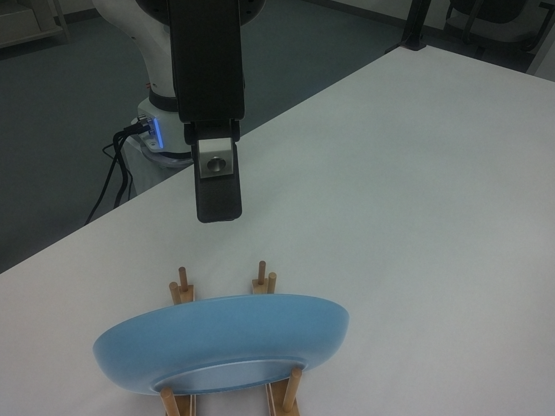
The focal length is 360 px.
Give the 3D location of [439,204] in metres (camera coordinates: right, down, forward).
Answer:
(0.284, -0.006, 0.643)

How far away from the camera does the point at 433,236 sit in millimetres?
586

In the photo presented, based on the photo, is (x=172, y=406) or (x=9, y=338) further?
(x=9, y=338)

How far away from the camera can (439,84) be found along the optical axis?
100.0 centimetres

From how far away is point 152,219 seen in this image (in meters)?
0.578

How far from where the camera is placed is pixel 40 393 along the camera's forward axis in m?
0.385

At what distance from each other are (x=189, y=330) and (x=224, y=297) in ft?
0.089

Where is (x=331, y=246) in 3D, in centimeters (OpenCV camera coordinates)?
(8.3, 6.0, 55.8)

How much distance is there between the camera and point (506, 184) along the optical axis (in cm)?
69.5

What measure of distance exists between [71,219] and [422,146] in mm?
1473

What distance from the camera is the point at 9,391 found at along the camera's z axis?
15.12 inches

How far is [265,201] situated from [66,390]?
37.8cm

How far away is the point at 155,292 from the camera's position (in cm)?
48.3

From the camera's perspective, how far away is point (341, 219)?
603 mm

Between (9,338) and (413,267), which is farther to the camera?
(413,267)

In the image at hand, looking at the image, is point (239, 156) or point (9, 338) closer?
point (9, 338)

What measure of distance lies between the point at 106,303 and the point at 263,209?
0.271 m
